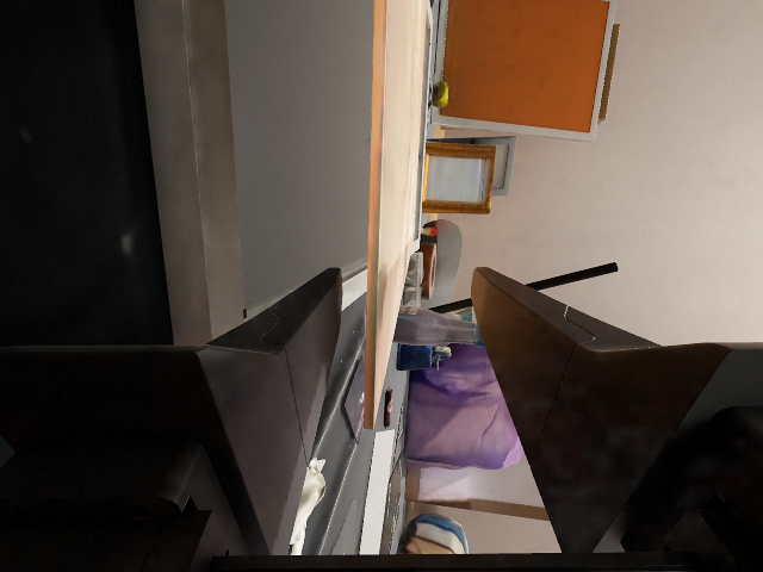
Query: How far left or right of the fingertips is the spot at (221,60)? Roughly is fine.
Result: Left 3 inches.
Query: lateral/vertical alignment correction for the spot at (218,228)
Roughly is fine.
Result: Left 3 inches, up 0 inches.
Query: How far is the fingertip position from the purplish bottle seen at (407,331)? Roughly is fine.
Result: About 13 inches.
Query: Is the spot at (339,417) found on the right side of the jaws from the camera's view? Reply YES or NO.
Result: NO.
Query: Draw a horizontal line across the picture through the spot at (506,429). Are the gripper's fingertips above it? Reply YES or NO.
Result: YES.
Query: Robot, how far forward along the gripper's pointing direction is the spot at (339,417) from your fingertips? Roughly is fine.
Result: About 6 inches.
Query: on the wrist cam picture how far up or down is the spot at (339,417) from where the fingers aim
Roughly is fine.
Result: Down 10 inches.
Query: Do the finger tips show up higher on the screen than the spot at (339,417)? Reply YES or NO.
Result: YES.
